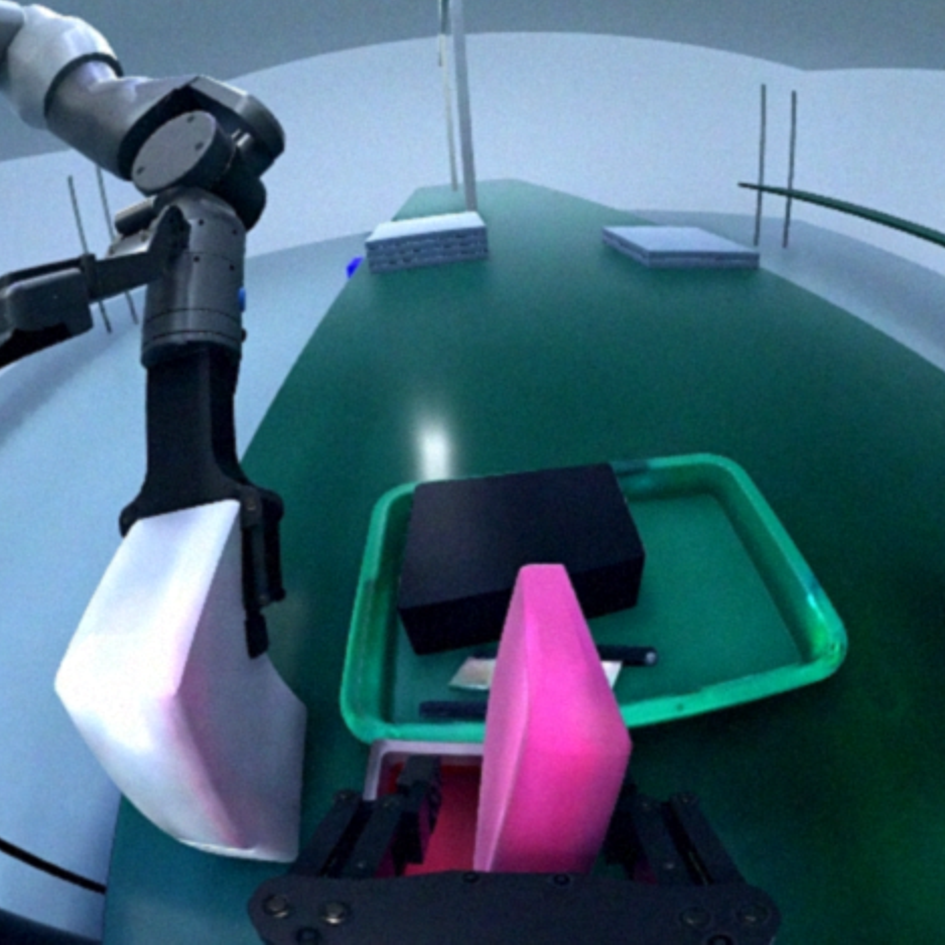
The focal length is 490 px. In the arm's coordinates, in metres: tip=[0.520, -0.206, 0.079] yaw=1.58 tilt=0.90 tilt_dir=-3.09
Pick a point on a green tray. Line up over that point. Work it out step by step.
Green tray: pixel (736, 563)
Where the gripper would land: (529, 838)
Offset right in the image ≈ 0.143 m
Offset up in the image ≈ 0.168 m
Image right, in the arm's axes = (cos(yaw), sin(yaw)) = (cos(1.58), sin(1.58)) = (-0.009, 1.000)
Image up, in the arm's axes = (-sin(yaw), cos(yaw)) = (-1.000, -0.009)
Move = offset right × image right + offset up × image up = 0.143 × (-0.009, 1.000) + 0.168 × (-1.000, -0.009) = (-0.169, 0.141) m
New position = tip + move = (0.520, -0.206) + (-0.169, 0.141) = (0.351, -0.065) m
Length of the move = √((-0.169)² + 0.141²) = 0.220 m
Already lined up (within 0.02 m)? 0.220 ≥ 0.02, so no
